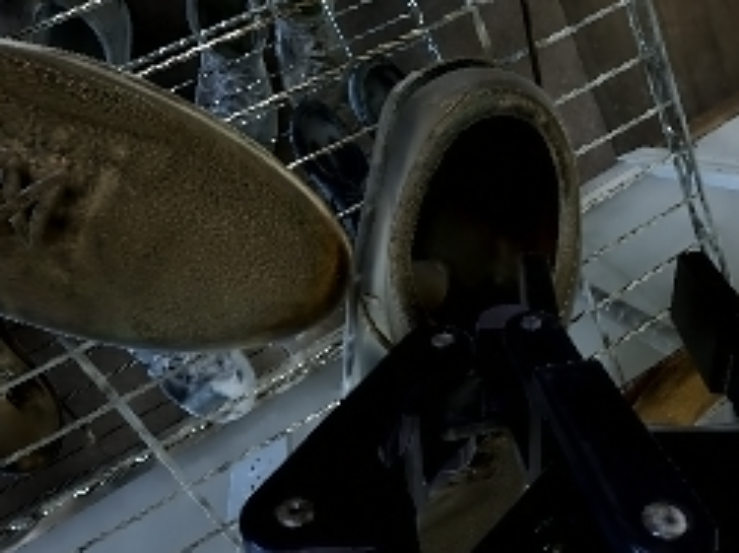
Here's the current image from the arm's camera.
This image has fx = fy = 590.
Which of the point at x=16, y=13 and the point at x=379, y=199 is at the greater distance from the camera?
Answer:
point at x=16, y=13
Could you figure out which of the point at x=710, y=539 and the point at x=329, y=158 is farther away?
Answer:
point at x=329, y=158
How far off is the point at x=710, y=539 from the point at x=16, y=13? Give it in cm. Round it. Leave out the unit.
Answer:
90
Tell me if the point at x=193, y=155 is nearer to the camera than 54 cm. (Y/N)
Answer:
Y
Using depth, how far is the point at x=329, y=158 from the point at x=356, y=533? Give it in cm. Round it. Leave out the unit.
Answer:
64
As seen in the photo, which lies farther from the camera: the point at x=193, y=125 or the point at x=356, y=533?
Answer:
point at x=193, y=125
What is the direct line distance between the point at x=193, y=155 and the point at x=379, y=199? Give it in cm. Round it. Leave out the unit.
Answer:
8
